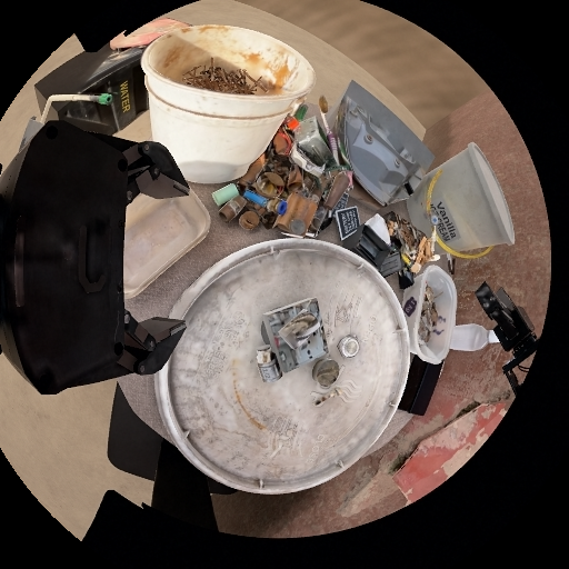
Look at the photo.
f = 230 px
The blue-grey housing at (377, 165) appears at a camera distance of 39 centimeters.
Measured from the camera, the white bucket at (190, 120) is 18 centimeters away.
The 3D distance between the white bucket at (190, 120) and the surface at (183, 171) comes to 11 centimeters.
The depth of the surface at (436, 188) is 42 centimeters.
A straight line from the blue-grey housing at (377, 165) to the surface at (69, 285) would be 49 centimeters long.
